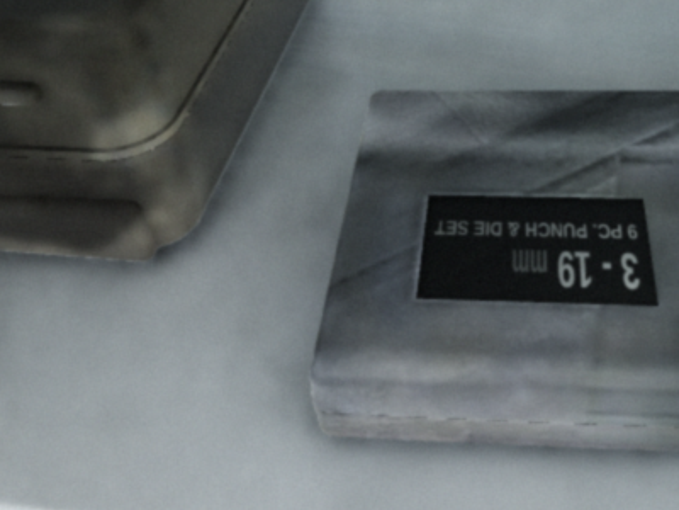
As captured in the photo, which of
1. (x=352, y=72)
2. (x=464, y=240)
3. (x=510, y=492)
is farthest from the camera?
(x=352, y=72)

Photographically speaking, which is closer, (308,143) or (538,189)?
(538,189)

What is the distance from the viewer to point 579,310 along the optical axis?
1.001ft

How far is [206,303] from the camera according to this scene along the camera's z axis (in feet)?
1.230

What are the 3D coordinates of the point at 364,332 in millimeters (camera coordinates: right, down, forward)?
(8, 26, 309)

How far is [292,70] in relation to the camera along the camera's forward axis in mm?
493

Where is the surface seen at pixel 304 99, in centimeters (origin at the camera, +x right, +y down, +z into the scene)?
(-1.8, -8.1, 47.2)

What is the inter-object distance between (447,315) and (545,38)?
24.0 cm

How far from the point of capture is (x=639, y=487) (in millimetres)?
292

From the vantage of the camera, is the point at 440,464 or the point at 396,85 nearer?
the point at 440,464

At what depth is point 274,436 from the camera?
32.4 cm

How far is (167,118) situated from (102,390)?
0.108 meters

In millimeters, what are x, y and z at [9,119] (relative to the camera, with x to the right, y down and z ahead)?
(-126, -52, 356)

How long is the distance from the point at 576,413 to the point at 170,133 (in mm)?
191

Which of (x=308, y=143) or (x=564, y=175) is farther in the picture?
(x=308, y=143)

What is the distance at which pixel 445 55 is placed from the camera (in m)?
0.488

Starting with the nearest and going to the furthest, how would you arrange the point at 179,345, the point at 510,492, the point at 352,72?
the point at 510,492 → the point at 179,345 → the point at 352,72

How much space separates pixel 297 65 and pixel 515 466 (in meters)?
0.273

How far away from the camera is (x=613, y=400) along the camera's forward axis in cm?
28.2

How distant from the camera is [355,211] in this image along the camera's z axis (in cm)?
35.4

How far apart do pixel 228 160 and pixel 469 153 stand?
120mm

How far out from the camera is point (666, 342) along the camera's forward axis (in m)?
0.291

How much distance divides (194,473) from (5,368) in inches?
3.82
